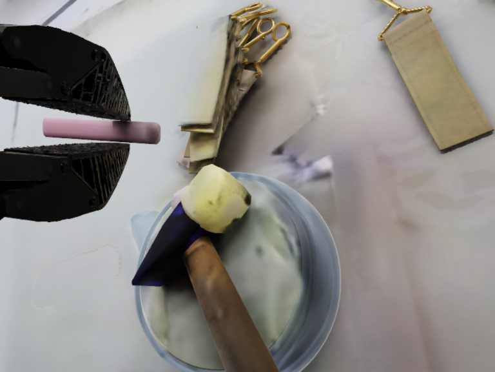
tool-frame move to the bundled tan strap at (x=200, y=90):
right 2.2 centimeters, up 3.6 centimeters, forward 9.7 centimeters
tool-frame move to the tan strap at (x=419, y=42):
right 19.1 centimeters, up 6.8 centimeters, forward 9.0 centimeters
